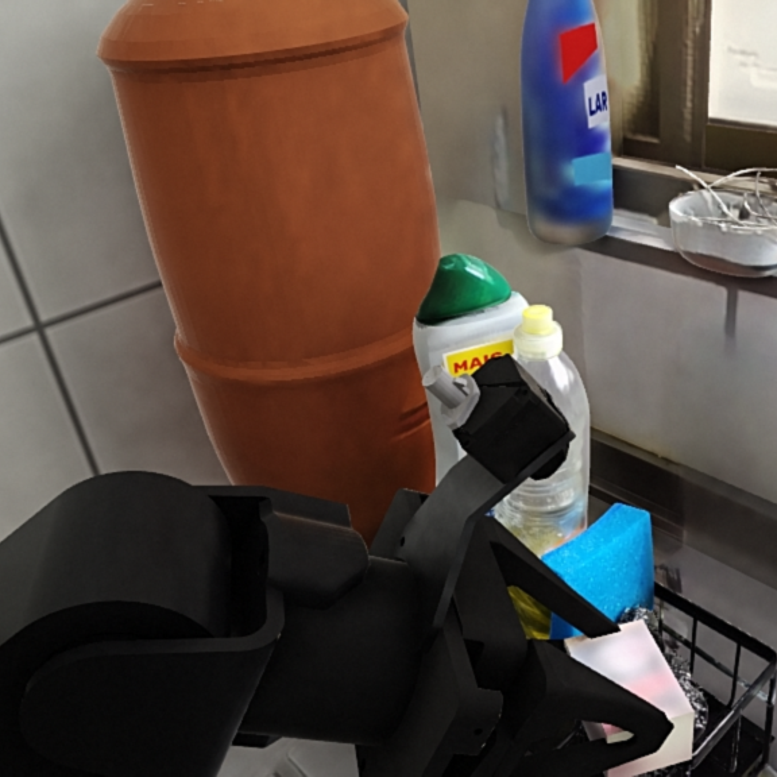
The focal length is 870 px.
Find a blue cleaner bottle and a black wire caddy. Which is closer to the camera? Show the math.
Blue cleaner bottle: at (578, 119), depth ≈ 60.3 cm
Black wire caddy: at (729, 743), depth ≈ 53.9 cm
Comparison: 53.9 < 60.3
Closer to the camera: black wire caddy
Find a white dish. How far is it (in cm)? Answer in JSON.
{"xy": [772, 228], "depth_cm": 54.6}
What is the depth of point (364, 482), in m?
0.577
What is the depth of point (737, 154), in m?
0.642
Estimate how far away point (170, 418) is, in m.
0.680
